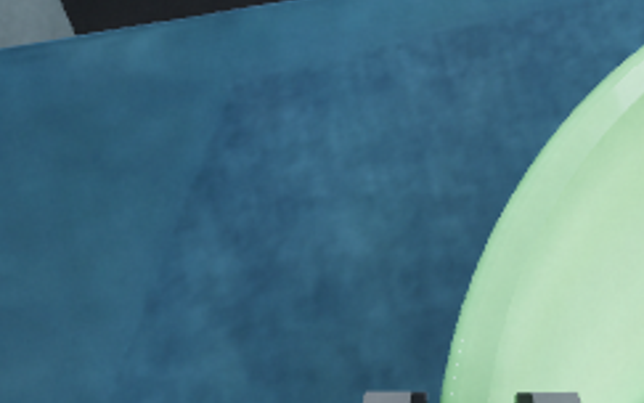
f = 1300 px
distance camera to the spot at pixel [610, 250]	18.0 centimeters
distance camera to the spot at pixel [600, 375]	21.7 centimeters
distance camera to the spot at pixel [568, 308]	17.7 centimeters
